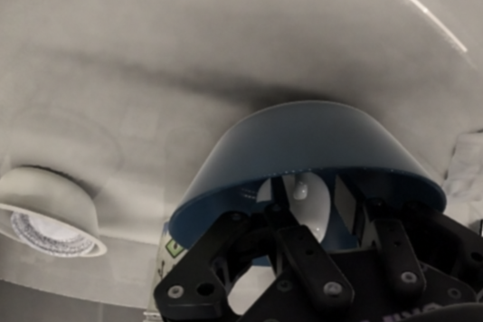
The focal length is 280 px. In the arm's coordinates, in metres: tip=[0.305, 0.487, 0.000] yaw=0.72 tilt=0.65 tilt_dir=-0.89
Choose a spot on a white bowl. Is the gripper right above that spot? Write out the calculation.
White bowl: pixel (70, 202)
Spot straight below the gripper: (303, 145)
Offset right in the picture: about -0.200 m
Offset up in the picture: about -0.036 m
Picture right, in the arm's axes = (cos(yaw), sin(yaw)) = (cos(0.72), sin(0.72)) = (0.752, 0.659)
Picture up, in the arm's axes = (-sin(yaw), cos(yaw)) = (-0.659, 0.752)
Move = offset right * picture right + offset up * picture up = -0.200 * (0.752, 0.659) + (-0.036) * (-0.659, 0.752) = (-0.127, -0.159) m
New position = tip + move = (0.305, 0.487) + (-0.127, -0.159) = (0.178, 0.328) m
Distance to move = sqrt((-0.127)^2 + (-0.159)^2) = 0.203 m
Lined up (within 0.02 m)? 0.203 >= 0.02, so no
